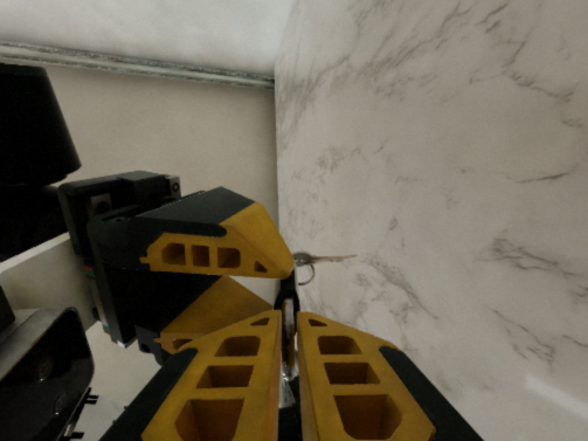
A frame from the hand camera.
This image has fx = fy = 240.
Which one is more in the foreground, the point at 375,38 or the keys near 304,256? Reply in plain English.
Comparing the point at 375,38 with the keys near 304,256, the nearer to the camera is the keys near 304,256.
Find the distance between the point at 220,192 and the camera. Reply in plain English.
The point at 220,192 appears at a camera distance of 5.4 inches.
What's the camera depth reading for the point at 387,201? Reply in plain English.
Along the camera's viewing axis, the point at 387,201 is 8.6 inches out.
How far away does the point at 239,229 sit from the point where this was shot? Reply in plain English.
The camera sees the point at 239,229 at a depth of 4.0 inches.
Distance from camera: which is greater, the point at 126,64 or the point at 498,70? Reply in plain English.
Depth comparison of the point at 126,64 and the point at 498,70: the farther is the point at 126,64.
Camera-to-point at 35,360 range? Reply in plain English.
The camera sees the point at 35,360 at a depth of 3.0 inches.
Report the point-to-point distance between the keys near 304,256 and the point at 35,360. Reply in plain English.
Going straight from the keys near 304,256 to the point at 35,360 covers 4.8 inches.
